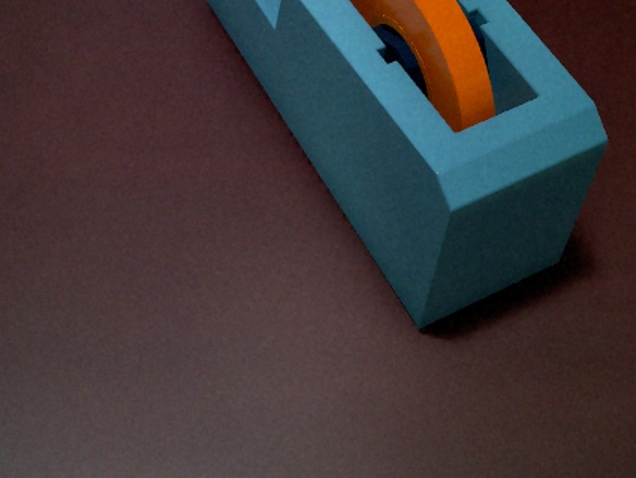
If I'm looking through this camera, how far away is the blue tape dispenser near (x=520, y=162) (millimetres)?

349

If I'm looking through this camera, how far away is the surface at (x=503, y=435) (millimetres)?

382

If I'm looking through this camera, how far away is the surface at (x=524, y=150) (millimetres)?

350

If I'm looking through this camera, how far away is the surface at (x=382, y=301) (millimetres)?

397

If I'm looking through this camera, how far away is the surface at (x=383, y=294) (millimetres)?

398

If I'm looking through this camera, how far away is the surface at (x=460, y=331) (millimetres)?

394

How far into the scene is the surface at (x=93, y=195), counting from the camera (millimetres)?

405

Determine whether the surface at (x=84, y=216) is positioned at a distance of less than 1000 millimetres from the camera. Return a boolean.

true

